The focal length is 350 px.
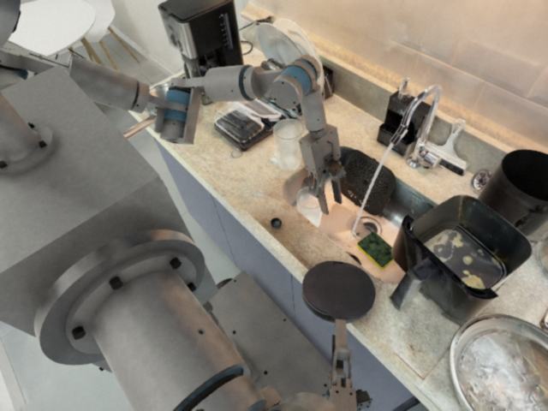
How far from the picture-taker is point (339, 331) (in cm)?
69.9

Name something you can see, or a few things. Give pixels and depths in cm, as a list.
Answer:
- squeegee (452, 158): 100.3 cm
- black air fryer basket (449, 257): 85.4 cm
- clear container (229, 121): 111.9 cm

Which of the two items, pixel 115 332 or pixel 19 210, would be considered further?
pixel 19 210

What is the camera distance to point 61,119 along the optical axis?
0.393 meters

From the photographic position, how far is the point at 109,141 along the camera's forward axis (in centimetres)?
36.4

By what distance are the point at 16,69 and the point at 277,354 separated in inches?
44.26

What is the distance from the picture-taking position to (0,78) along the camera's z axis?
549mm

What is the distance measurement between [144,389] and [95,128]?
264 mm

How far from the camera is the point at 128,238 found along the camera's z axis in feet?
1.025

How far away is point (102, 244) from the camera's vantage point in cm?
33.3

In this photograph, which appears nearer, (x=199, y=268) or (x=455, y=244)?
(x=199, y=268)

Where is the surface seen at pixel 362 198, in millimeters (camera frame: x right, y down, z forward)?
(286, -23, 1139)

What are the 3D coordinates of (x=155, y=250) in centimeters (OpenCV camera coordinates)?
(-11.1, 4.2, 32.9)

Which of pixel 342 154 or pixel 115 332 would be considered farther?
pixel 342 154

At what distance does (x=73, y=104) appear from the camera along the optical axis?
1.339 feet

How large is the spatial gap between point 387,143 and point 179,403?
97.7 cm

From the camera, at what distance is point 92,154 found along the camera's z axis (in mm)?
354

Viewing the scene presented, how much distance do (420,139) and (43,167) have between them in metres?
0.893
